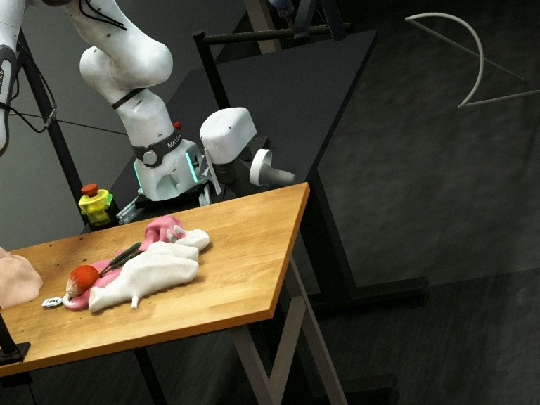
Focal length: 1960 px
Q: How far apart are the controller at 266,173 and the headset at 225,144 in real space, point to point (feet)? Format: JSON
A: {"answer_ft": 0.4}
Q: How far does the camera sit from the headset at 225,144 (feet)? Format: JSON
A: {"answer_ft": 15.0}
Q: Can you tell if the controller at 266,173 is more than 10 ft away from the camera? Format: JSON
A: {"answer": true}
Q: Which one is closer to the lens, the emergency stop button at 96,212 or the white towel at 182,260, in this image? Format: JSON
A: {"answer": "white towel"}
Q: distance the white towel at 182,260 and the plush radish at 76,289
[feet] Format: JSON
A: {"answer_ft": 0.8}
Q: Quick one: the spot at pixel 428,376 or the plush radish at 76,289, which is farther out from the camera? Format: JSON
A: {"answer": "spot at pixel 428,376"}
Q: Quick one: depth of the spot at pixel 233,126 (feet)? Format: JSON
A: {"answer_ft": 15.1}
